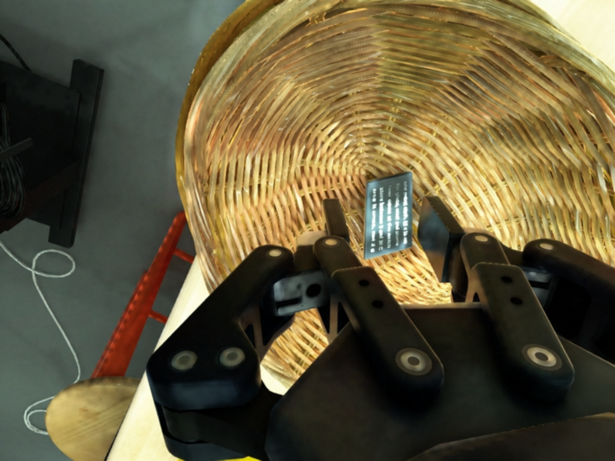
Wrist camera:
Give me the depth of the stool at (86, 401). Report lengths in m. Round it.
I'd say 0.77 metres.
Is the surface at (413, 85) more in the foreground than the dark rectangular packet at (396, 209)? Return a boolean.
True
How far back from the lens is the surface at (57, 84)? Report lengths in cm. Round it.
I'd estimate 100 centimetres.
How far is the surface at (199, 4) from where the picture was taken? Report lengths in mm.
1007 millimetres from the camera.
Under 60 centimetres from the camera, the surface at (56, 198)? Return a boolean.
False
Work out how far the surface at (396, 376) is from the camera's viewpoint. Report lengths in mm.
It's 73 millimetres away.
